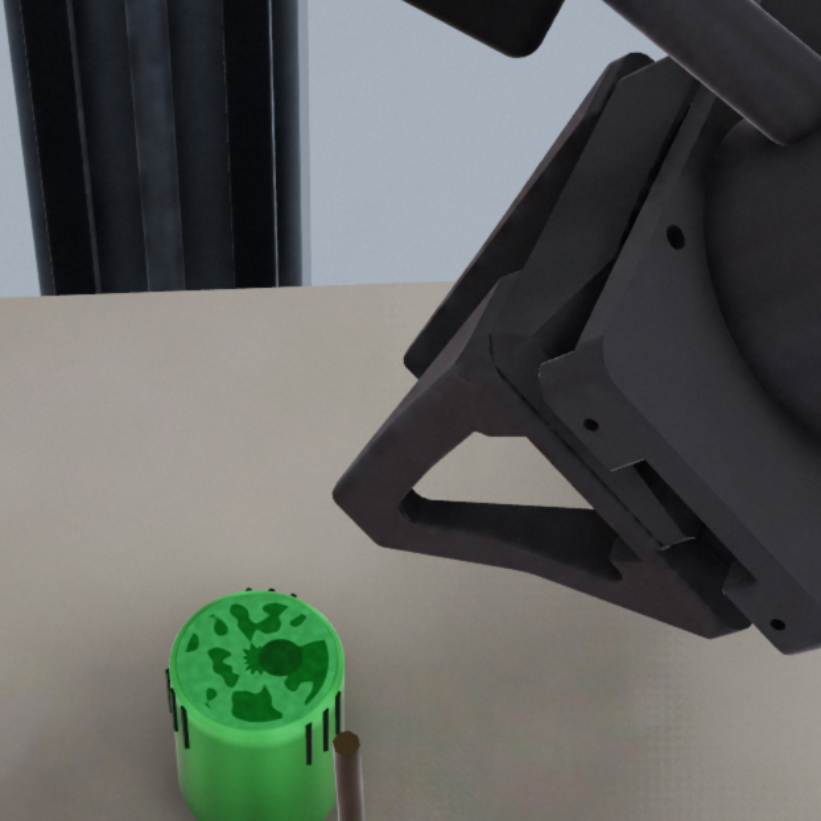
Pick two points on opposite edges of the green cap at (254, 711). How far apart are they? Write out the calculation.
Actual size: about 3.6 cm
Endpoints: (170, 711), (344, 711)
Size in pixels = 344 - 170 = 174 px
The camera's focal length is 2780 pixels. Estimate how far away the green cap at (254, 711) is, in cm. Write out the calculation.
Distance = focal length * actual size / size in pixels = 2780 * 3.6 / 174 = 57.5 cm
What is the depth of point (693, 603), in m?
0.44
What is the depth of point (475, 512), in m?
0.48
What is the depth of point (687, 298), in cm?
41.2
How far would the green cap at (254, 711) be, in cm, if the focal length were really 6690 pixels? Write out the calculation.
Distance = focal length * actual size / size in pixels = 6690 * 3.6 / 174 = 138.4 cm
